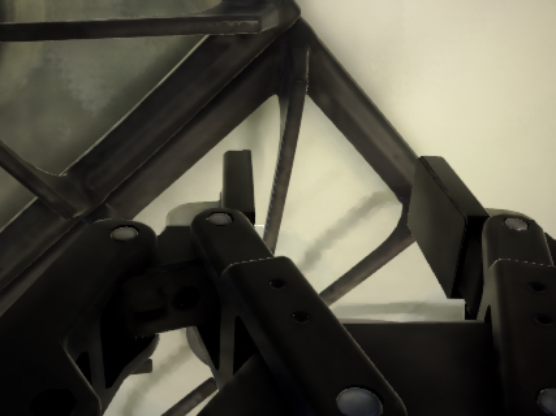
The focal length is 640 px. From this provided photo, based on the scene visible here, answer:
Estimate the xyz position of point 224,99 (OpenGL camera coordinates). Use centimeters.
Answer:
(-2.4, 4.9, -28.8)

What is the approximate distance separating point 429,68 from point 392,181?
5.8 centimetres

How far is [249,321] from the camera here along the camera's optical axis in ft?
0.320

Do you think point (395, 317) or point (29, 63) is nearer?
point (29, 63)

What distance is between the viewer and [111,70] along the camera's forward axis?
1.019ft

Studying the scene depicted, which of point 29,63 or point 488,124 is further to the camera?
point 488,124

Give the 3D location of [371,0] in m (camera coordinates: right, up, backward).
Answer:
(0.042, 0.092, -0.286)

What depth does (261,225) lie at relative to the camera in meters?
0.362

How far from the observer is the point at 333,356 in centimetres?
8.6

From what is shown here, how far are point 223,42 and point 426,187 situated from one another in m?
0.145

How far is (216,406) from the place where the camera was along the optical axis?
0.087 m

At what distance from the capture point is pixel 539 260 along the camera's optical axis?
0.120 metres

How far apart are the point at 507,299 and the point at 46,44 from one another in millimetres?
263

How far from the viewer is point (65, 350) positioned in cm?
9.2

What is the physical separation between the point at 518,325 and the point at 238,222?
55 millimetres

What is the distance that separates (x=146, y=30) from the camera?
249mm

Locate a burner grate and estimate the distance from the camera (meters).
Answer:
(64,198), 0.277 meters

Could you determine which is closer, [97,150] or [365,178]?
[97,150]
